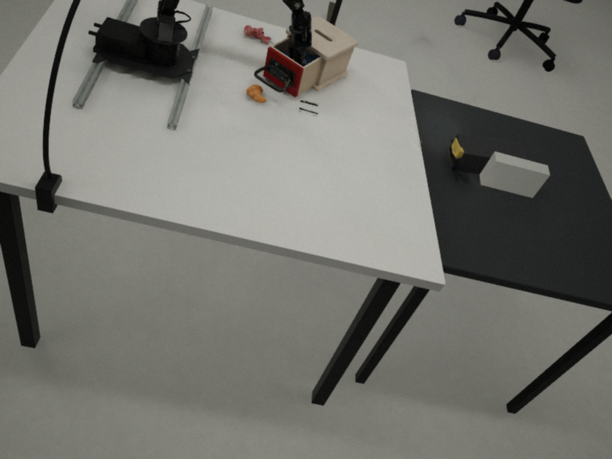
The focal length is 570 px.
lens-to-wooden drawer box at 298,81 distance (cm): 147
point 404,91 depth value (cm): 168
point 34,162 depth estimate (cm): 113
3D distance between point 515,396 and the wooden drawer box at 298,81 (cm): 123
